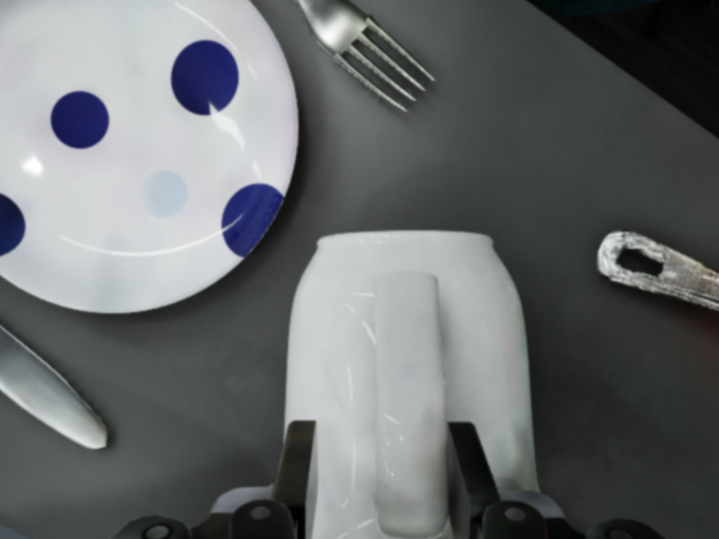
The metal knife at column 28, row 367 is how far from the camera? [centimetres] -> ~27 cm
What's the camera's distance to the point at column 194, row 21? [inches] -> ~10 in
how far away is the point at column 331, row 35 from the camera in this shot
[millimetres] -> ~271 mm
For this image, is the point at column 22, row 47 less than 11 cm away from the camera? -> No
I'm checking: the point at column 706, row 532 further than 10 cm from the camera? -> Yes
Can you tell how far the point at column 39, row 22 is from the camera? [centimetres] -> ~26 cm
